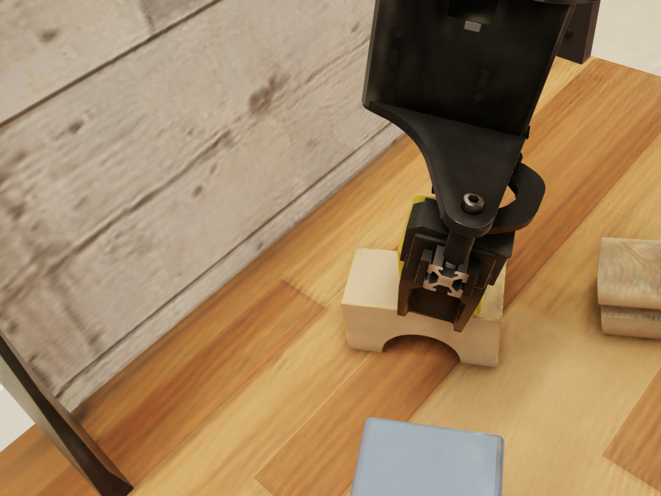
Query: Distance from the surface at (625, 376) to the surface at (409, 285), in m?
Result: 0.110
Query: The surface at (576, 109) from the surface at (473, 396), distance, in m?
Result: 0.188
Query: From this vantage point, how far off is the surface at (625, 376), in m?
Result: 0.247
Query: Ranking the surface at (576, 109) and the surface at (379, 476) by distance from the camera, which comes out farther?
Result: surface at (576, 109)
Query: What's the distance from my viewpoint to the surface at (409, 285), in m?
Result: 0.191
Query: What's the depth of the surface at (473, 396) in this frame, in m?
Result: 0.250
